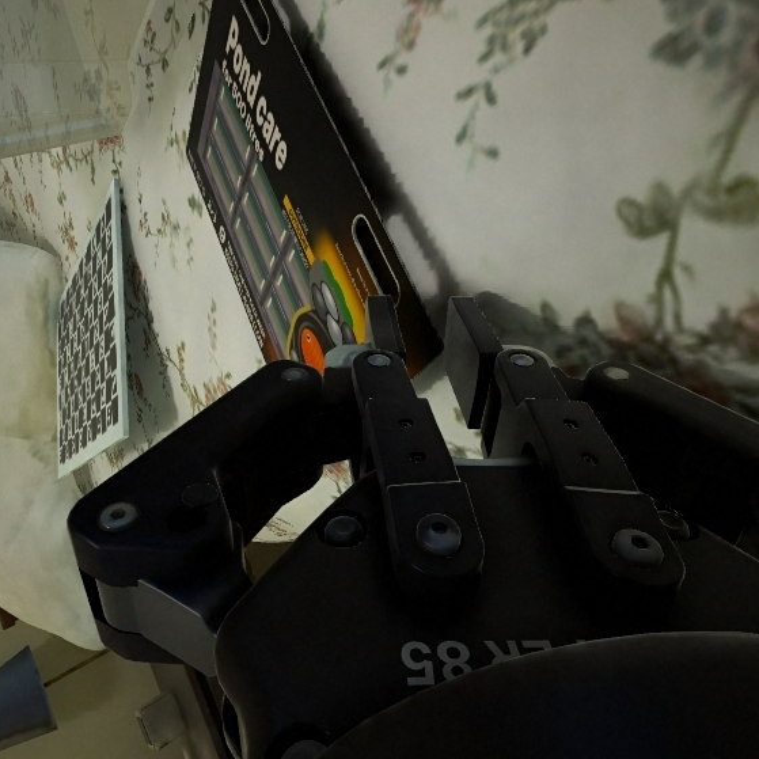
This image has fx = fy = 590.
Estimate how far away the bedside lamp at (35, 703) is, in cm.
145.0
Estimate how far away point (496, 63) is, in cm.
15.6
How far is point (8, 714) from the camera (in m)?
1.374
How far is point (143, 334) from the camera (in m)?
0.468
